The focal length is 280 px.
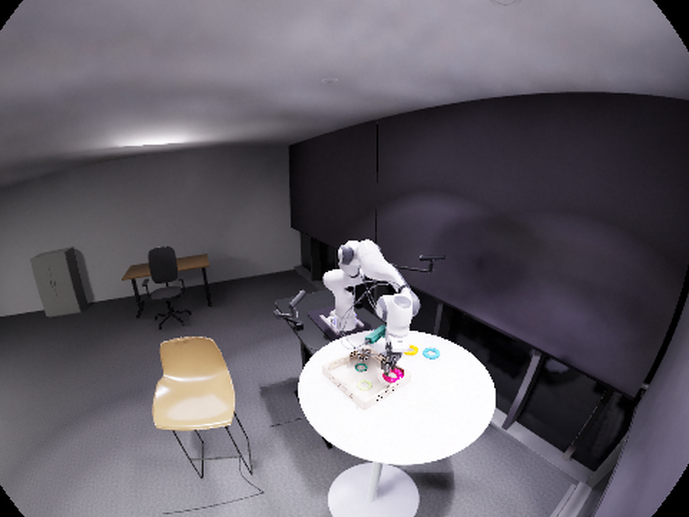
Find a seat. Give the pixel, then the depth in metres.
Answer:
(199, 385), 1.508 metres

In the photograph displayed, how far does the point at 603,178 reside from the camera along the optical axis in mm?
1057

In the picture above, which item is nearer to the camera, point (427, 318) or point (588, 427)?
point (588, 427)

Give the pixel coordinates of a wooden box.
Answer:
[333,370]

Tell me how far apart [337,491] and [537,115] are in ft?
9.411

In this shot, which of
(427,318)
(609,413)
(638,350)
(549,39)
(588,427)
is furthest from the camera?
(427,318)

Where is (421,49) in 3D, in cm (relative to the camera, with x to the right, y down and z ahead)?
(36.8, -97.5, 102.3)

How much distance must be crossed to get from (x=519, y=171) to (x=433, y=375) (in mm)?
1411

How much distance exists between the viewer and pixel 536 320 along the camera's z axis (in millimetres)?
1590

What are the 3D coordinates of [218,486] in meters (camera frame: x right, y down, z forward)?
(-0.915, 1.681, 1.434)

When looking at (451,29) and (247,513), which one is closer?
(451,29)

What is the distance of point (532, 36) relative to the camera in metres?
0.678

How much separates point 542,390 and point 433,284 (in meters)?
1.382

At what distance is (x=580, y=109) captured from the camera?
1064 mm

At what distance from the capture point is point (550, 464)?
137.9cm

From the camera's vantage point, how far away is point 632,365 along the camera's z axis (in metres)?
0.939

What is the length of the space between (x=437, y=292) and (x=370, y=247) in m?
1.439

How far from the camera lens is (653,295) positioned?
33.20 inches

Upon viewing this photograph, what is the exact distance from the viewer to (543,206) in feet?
4.785
